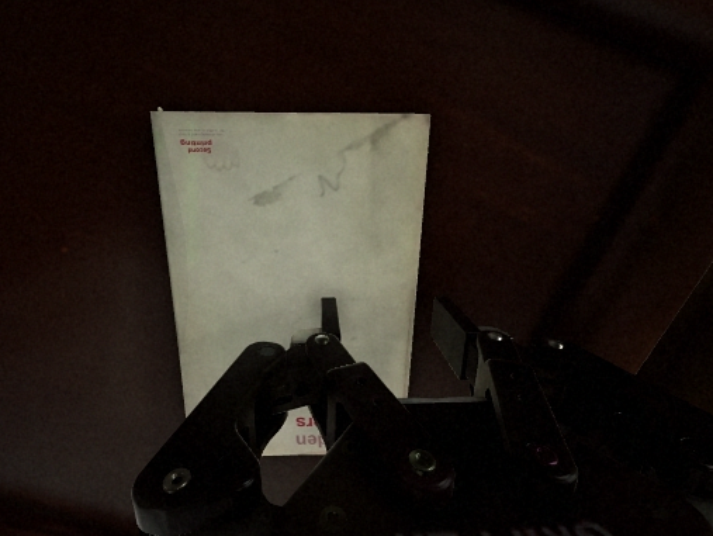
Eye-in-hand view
which one closer to camera, the spot at (x=183, y=438) or the spot at (x=152, y=239)? Reply in plain English.
Answer:
The spot at (x=183, y=438), by the look of it.
Which one is more in the foreground, the spot at (x=387, y=512) or the spot at (x=48, y=436)? Reply in plain English.
Answer:
That's the spot at (x=387, y=512).
How far is the spot at (x=328, y=509) from where the picture was taken? Reply in plain English.
Answer:
Its depth is about 65 mm.
Camera-to-spot at (x=415, y=47) range? Reply in plain English.
Answer:
Roughly 149 mm.
Say the depth of the spot at (x=546, y=132). Reply in plain English.
Answer:
164 mm from the camera.
Could you work out the distance between the spot at (x=48, y=436) and the spot at (x=183, y=438)? Reply in plain English.
Answer:
Just about 205 mm.
